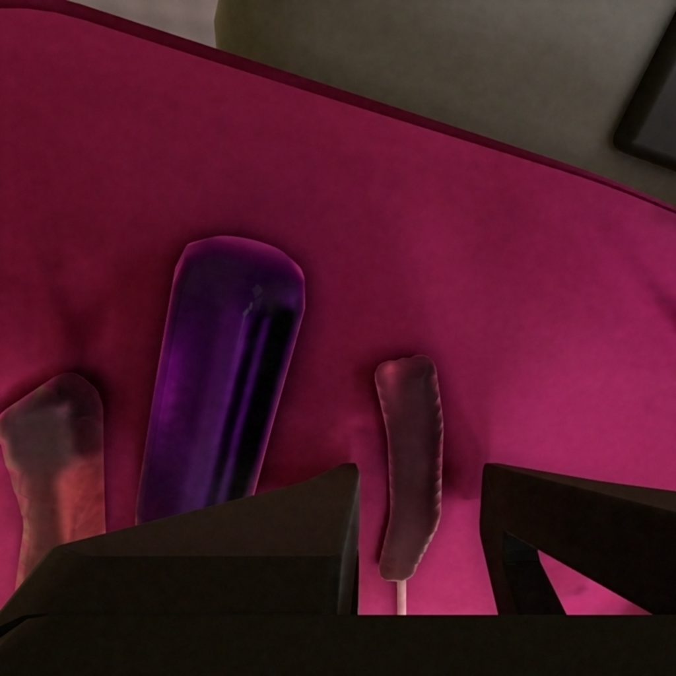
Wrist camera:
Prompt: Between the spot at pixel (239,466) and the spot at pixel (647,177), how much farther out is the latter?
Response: About 10.5cm.

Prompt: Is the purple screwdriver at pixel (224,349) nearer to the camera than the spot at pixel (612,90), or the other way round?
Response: The purple screwdriver at pixel (224,349).

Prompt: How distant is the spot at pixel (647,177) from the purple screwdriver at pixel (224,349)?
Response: About 17.7cm.

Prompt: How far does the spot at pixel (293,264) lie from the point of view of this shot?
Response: About 8.9cm.

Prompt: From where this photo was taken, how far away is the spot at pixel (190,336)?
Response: About 8.4cm.

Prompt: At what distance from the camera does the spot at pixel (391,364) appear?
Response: About 10.0cm.

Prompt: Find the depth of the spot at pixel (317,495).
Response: About 6.2cm.

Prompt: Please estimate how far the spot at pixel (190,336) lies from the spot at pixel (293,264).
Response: About 1.8cm.

